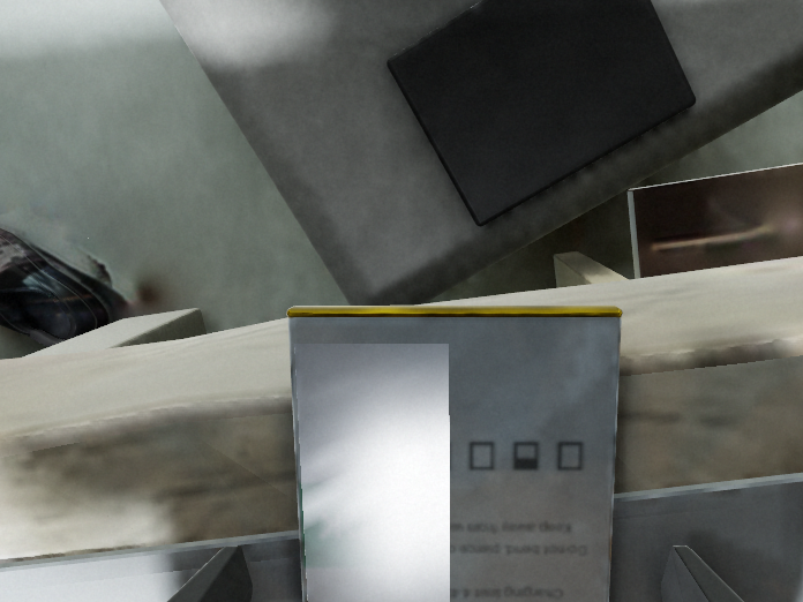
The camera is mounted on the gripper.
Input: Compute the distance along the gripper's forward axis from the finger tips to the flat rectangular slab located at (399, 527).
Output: 0.2 in.
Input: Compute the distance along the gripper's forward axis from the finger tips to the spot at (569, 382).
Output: 0.7 in.
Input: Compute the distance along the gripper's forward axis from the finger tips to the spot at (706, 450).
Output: 0.7 in.
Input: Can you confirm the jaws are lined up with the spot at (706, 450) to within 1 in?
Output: no
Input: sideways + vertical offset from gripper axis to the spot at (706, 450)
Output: In gripper coordinates, pointing the fingers straight at the spot at (706, 450) calls for a shift of 2.1 in right and 0.6 in up.
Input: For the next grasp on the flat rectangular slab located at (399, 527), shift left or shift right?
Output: For the flat rectangular slab located at (399, 527), it's left.
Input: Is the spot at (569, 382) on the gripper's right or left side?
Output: That's right.
